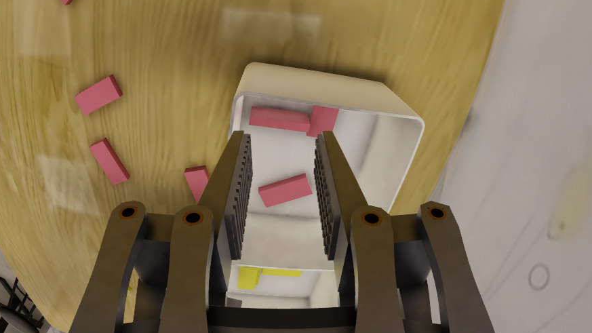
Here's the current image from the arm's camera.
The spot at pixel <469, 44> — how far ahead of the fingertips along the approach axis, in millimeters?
about 115 millimeters

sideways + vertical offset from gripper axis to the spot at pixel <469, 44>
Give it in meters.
0.162 meters right; 0.038 meters up

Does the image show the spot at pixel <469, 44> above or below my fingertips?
above

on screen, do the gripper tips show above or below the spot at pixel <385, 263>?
above

